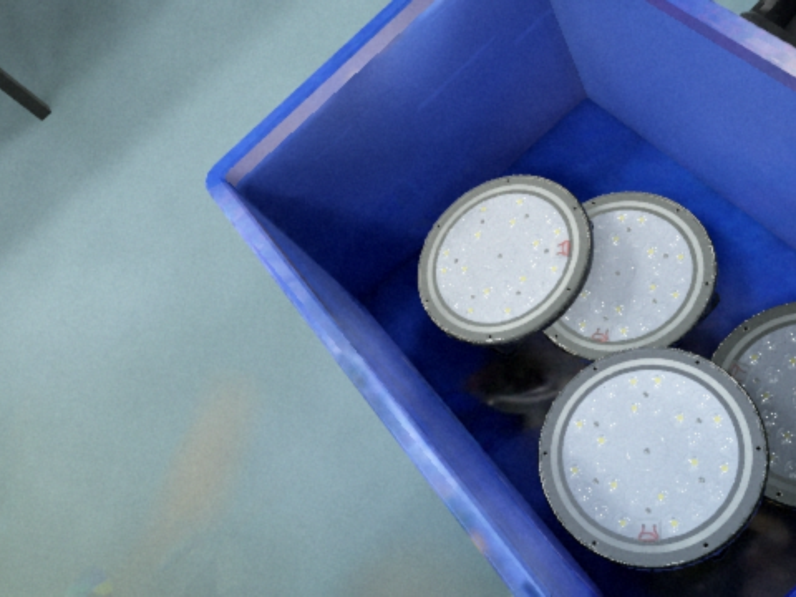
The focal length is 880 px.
### Can I get the width of the round light at pixel 652,422? Give it in centimetres. Return JSON.
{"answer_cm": 20.2}

### what is distance of the round light at pixel 652,422 to the camera
Give it in centimetres. Return JSON.
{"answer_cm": 78.6}

